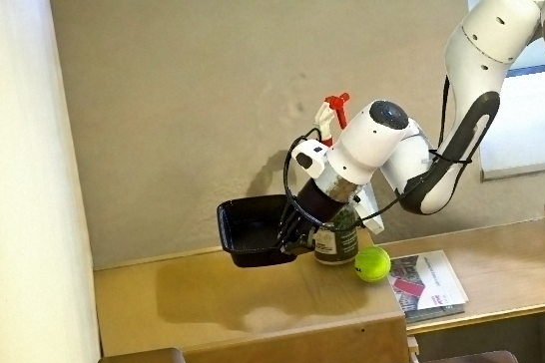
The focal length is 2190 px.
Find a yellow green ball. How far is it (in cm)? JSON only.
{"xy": [379, 266], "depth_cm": 401.7}
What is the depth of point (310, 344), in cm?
391.9
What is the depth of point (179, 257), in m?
4.219
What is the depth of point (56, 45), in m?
4.077
